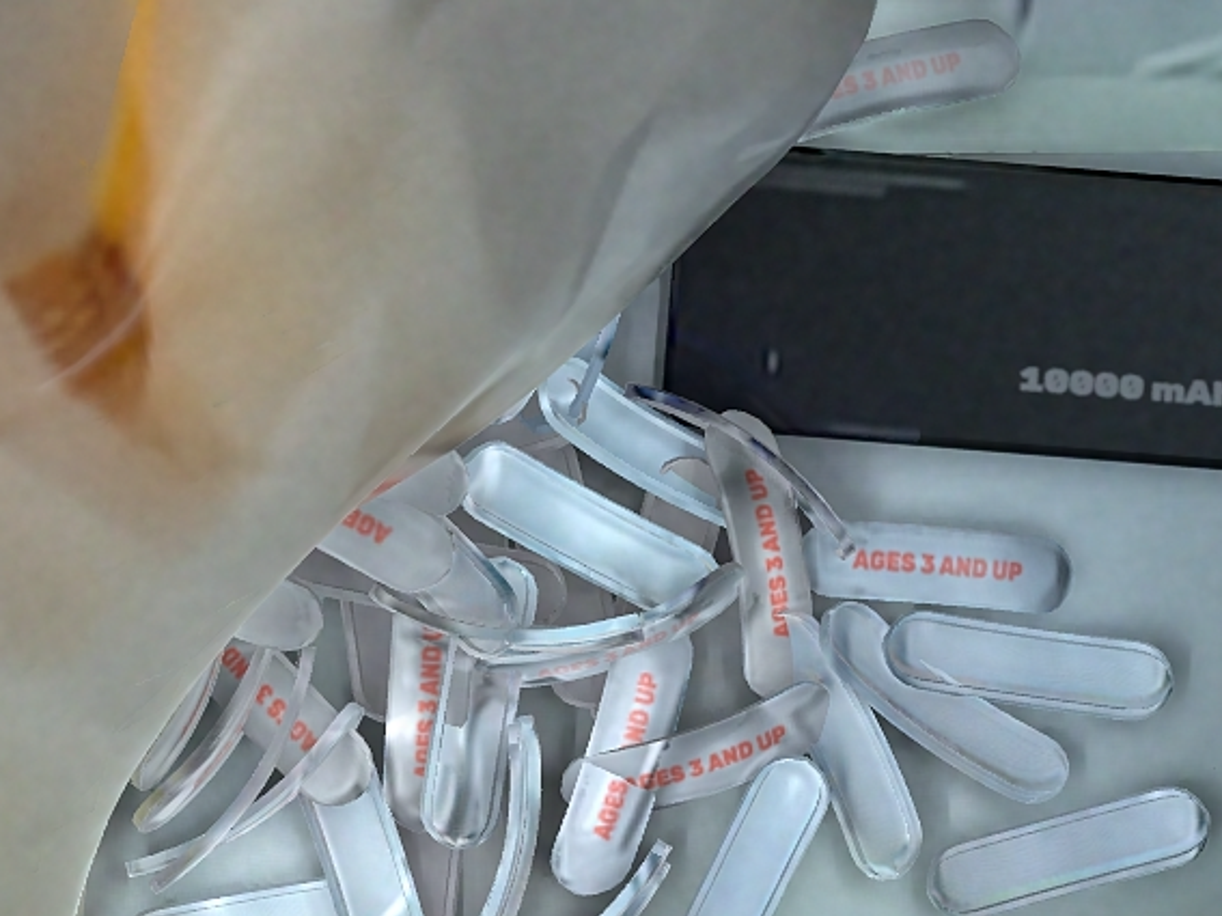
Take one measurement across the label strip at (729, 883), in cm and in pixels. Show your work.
Physical size ~ 2.1 cm
Opposite edges: (704, 871), (777, 907)
Size in the image = sqrt((777 - 704)**2 + (907 - 871)**2) = 81 px
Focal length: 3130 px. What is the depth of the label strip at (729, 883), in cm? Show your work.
Depth = focal length * physical size / size in the image = 3130 * 2.1 / 81 = 81.1 cm
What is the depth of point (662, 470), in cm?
80.5
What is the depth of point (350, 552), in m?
0.770
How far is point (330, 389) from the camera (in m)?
0.680
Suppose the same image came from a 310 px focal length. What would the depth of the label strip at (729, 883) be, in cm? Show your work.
Depth = focal length * physical size / size in the image = 310 * 2.1 / 81 = 8.0 cm
